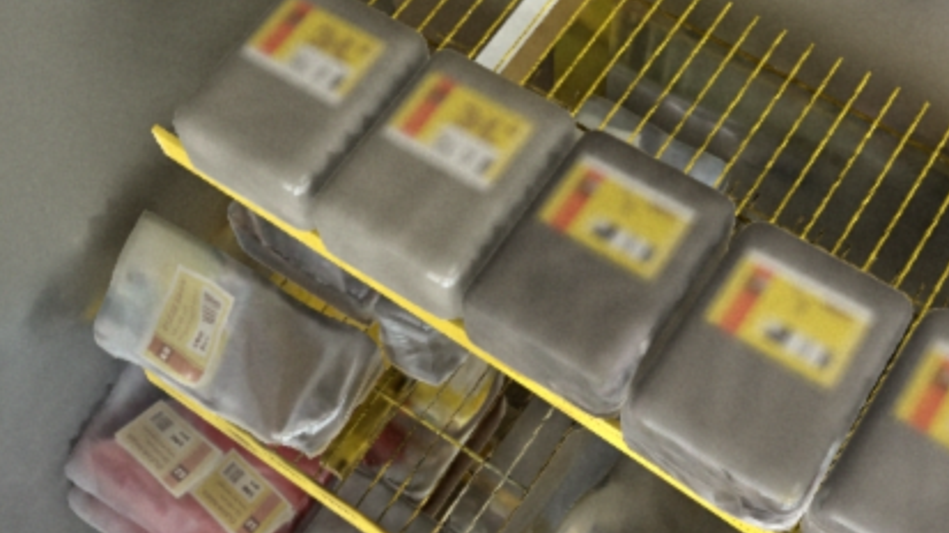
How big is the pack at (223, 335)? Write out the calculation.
True size ≈ 25.4 cm
Opposite edges: (112, 273), (353, 408)
Size in the image = √((353 - 112)² + (408 - 273)²) = 276 px
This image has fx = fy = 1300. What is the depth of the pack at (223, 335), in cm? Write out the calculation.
Distance from the camera = focal length × true size / size in the image = 1300 × 25.4 / 276 = 119.6 cm
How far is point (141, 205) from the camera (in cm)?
126.6
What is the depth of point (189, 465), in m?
1.330
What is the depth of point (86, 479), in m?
1.358
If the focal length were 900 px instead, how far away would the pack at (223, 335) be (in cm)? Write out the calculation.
Distance from the camera = focal length × true size / size in the image = 900 × 25.4 / 276 = 82.8 cm
